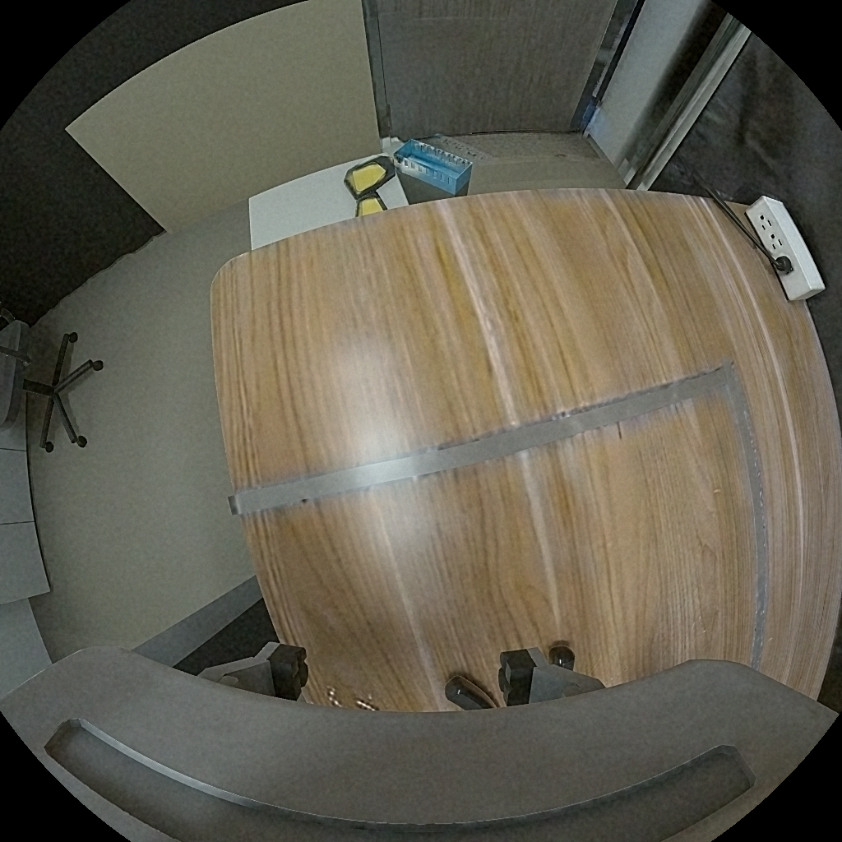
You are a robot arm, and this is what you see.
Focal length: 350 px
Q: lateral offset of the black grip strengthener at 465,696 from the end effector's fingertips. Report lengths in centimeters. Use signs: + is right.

4.0

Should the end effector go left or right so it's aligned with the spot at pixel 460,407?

right

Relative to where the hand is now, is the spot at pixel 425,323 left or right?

right

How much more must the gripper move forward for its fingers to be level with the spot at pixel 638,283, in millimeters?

116

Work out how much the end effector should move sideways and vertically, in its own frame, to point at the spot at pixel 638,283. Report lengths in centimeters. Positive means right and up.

20.5, 23.9

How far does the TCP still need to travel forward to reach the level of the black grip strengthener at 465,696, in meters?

0.097

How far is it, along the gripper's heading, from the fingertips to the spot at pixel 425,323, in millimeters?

119

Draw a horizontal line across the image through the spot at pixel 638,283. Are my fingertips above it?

no

